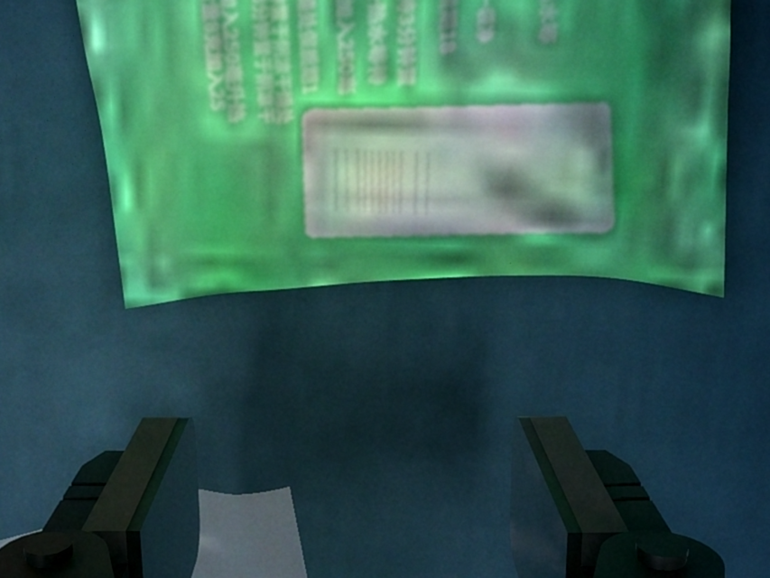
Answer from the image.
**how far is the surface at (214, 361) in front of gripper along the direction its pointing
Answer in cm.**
3.2 cm

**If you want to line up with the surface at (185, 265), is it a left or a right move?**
left

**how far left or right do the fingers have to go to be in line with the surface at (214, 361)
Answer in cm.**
left 2.3 cm

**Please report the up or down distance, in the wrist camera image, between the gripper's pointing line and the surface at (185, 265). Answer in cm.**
up 2.6 cm

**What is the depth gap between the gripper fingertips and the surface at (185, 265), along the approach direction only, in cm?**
2.9 cm

